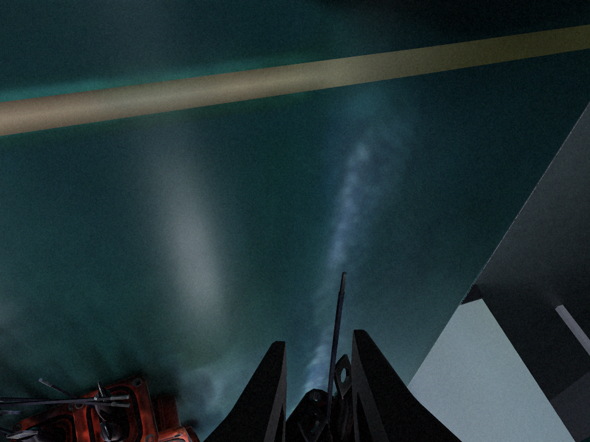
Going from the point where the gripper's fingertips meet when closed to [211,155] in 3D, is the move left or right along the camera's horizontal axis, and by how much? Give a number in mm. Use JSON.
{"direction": "left", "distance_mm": 35}

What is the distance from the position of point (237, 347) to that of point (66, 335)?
0.096 m

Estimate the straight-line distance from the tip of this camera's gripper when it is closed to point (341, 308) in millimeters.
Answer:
15

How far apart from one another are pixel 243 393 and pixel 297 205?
0.363 feet

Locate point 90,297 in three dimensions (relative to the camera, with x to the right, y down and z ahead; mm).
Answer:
(-86, 32, 198)

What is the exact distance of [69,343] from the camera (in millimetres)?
219

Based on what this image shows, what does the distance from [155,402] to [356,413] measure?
219mm

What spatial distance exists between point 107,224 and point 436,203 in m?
0.149

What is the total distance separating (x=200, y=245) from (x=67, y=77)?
87 mm

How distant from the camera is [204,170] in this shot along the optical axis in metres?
0.164

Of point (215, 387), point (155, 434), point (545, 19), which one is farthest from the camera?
point (215, 387)

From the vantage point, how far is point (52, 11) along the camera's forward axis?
11.2 cm

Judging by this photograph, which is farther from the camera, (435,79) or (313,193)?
(313,193)

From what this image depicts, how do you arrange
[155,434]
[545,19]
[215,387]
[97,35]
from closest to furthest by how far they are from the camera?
1. [97,35]
2. [545,19]
3. [155,434]
4. [215,387]

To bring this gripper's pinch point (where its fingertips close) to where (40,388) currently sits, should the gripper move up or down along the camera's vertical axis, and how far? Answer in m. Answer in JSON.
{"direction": "down", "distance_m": 0.051}

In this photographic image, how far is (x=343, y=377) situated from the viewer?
37.9cm

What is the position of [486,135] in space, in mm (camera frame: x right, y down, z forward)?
(83, -37, 199)

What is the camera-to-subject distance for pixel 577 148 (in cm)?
162.4

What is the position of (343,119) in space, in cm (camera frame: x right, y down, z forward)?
(1.7, -3.7, 16.6)

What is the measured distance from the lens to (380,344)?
0.350 m

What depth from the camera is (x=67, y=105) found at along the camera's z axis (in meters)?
0.131

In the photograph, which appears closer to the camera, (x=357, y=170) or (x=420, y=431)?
(x=420, y=431)

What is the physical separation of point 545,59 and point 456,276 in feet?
0.524

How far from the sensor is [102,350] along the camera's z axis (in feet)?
0.764

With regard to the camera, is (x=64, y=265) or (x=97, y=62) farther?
(x=64, y=265)

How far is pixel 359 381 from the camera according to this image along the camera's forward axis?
0.101 m

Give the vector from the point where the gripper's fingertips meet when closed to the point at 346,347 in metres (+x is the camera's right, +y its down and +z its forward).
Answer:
(0.031, 0.057, 0.212)
